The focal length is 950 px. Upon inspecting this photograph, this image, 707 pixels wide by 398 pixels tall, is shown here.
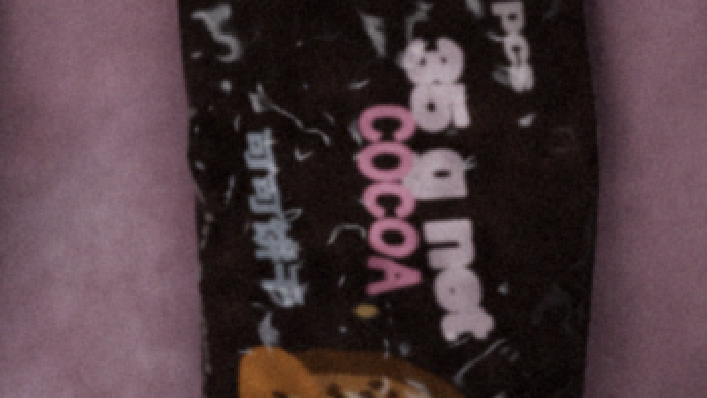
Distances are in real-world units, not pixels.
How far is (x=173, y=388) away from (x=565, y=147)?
103 mm

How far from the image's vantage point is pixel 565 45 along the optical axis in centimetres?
18.4

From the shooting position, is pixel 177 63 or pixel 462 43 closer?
pixel 462 43

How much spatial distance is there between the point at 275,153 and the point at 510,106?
48 mm

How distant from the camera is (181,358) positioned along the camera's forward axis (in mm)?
217

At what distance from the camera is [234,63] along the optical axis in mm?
194

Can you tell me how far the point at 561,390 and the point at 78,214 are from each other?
111mm

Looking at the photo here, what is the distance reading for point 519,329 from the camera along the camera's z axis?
0.617 feet

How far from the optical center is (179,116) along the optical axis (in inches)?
8.23

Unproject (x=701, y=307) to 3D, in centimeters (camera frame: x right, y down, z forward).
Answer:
(7.9, 2.5, 21.2)

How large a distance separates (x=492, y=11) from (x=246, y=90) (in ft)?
0.169

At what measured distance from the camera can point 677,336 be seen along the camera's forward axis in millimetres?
213

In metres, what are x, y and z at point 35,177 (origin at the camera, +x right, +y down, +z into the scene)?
(-0.069, -0.005, 0.212)

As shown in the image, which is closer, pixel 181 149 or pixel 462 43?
pixel 462 43

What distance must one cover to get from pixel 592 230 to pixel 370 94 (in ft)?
0.171

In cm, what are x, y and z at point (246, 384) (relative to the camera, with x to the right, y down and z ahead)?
(-2.2, 3.9, 20.3)

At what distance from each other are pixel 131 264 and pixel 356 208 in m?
0.057

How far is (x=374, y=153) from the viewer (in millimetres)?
187

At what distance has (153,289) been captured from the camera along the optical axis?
0.706 ft

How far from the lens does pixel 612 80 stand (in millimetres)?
205
